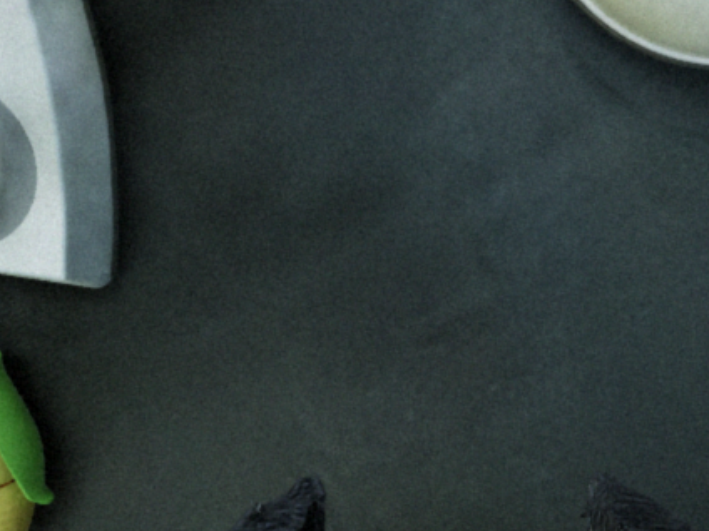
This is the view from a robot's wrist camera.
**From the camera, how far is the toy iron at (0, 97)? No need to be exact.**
22 cm

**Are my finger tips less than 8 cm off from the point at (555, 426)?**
nope

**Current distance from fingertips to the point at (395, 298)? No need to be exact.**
12 cm

